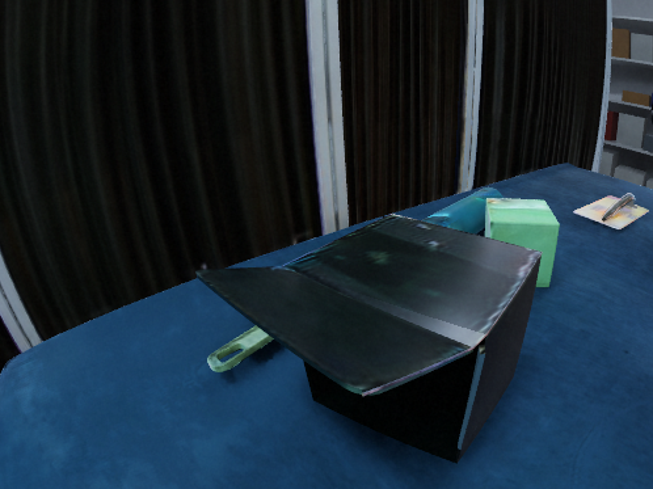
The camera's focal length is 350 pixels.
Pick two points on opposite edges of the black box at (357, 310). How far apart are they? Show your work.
True span ≈ 13.1 cm
Opposite edges: (332, 410), (382, 217)
Span in the image = √((382 - 332)² + (410 - 217)²) = 199 px
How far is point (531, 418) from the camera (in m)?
0.189
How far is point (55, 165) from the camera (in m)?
0.273
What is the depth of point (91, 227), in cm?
32.7
